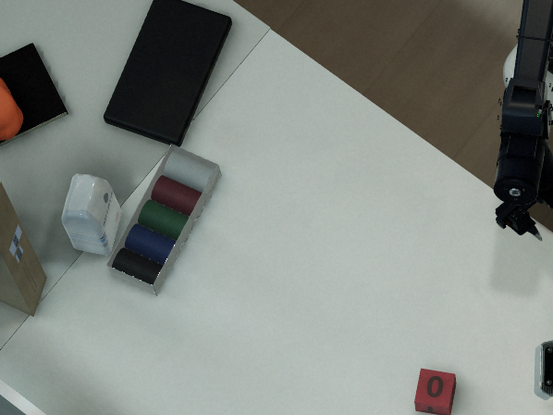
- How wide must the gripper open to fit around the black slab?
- 12 centimeters.
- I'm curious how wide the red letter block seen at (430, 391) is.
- 5 centimeters.
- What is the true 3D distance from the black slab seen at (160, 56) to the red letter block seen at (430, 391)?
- 65 centimeters.
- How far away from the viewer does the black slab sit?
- 451 centimeters.
